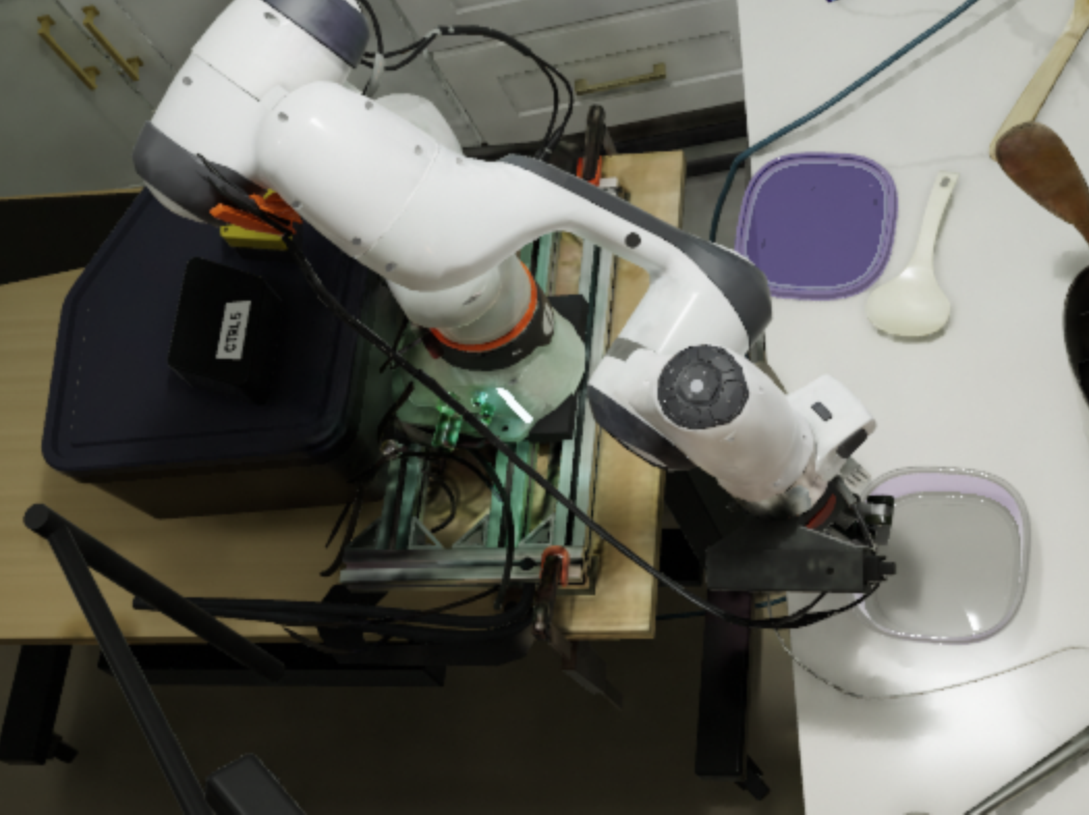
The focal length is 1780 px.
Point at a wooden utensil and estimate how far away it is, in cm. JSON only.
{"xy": [1044, 154], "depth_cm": 154.7}
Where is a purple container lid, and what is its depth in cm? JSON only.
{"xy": [783, 227], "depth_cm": 183.6}
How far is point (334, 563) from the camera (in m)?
1.980
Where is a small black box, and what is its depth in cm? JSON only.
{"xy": [225, 359], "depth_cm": 184.4}
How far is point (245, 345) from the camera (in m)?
1.846
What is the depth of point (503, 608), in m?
1.929
